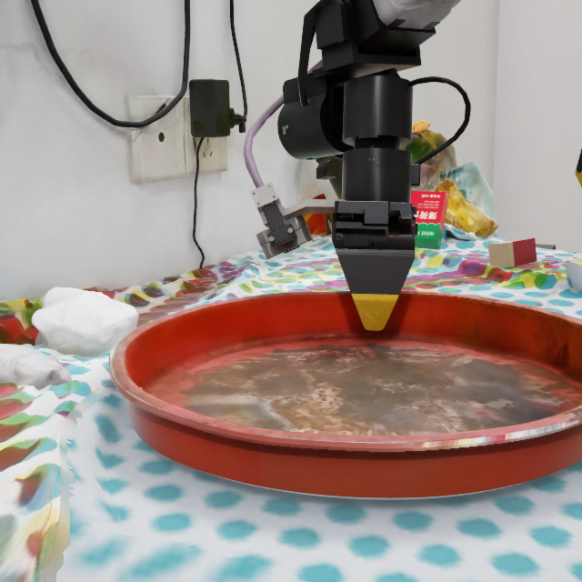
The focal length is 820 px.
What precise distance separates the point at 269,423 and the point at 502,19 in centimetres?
189.4

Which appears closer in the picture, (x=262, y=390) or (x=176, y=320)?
(x=262, y=390)

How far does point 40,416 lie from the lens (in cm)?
45.2

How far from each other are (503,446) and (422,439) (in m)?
0.046

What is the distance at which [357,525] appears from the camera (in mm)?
392

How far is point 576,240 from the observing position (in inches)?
85.04

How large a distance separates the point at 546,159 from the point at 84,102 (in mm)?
1649

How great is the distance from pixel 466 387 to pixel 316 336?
0.165m

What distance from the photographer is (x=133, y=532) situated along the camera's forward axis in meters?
0.388

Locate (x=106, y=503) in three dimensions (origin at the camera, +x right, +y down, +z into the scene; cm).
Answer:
(-9.1, 10.5, 40.8)

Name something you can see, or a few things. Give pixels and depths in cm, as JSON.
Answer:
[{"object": "black charger", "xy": [211, 109], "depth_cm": 88.4}, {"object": "dotted cloth", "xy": [451, 237], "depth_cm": 112.0}, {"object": "black cord", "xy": [48, 44], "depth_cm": 71.0}, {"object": "red round tray", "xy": [208, 400], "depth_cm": 54.4}]

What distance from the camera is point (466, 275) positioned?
3.067ft

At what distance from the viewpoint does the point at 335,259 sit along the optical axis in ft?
3.421

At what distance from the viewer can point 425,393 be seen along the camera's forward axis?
0.551m

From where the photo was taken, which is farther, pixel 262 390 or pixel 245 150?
pixel 245 150

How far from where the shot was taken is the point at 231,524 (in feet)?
1.295

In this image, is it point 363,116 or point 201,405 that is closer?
point 201,405

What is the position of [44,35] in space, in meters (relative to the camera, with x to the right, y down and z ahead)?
(-0.212, -0.219, 0.706)
